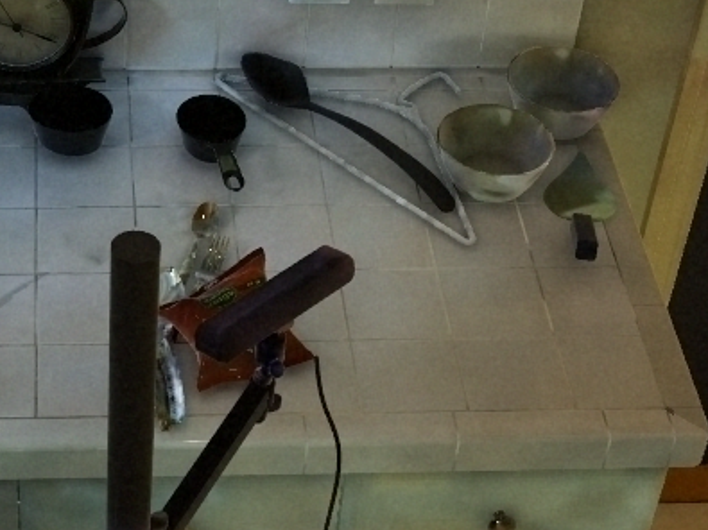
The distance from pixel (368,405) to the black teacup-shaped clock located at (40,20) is 0.63 meters.
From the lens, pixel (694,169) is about 2.57 meters away.
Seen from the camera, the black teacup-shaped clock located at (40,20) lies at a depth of 2.23 meters.
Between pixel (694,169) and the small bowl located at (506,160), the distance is 0.38 meters.
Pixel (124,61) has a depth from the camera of 2.35 meters.
